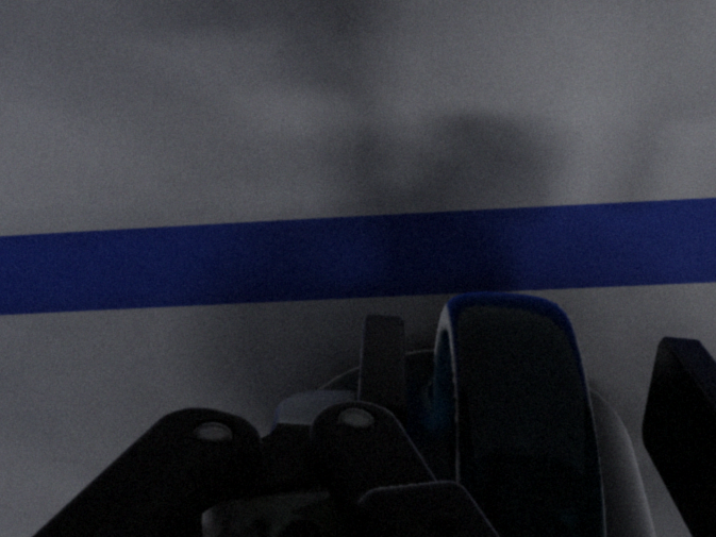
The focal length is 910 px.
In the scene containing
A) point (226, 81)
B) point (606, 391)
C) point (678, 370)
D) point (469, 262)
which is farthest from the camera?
point (606, 391)

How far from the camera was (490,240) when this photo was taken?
199 millimetres

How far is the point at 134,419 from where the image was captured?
9.65 inches

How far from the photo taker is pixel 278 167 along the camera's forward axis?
188mm

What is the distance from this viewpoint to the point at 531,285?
20.7 centimetres

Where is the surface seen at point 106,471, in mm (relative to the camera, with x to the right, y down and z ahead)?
(-29, 23, 106)

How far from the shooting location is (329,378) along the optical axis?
0.230 meters

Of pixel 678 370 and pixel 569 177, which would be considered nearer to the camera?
pixel 678 370

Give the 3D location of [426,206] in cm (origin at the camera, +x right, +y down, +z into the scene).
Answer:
(1.4, -1.3, 19.3)

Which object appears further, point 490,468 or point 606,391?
point 606,391

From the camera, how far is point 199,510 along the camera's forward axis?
0.350ft

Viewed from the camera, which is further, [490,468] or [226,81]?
[226,81]

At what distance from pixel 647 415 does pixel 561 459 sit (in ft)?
0.090

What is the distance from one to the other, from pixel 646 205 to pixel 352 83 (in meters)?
0.067

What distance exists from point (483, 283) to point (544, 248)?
0.054 feet

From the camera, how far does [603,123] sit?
17.8 centimetres

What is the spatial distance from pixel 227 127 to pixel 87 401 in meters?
0.097

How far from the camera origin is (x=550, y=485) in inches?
5.80

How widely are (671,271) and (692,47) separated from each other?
55 millimetres

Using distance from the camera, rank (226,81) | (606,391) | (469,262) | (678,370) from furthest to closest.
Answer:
(606,391), (469,262), (226,81), (678,370)

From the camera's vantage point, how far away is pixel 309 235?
0.656 feet

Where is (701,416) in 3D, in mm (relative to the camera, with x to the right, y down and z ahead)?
(54, 23, 142)

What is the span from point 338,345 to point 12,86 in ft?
0.307
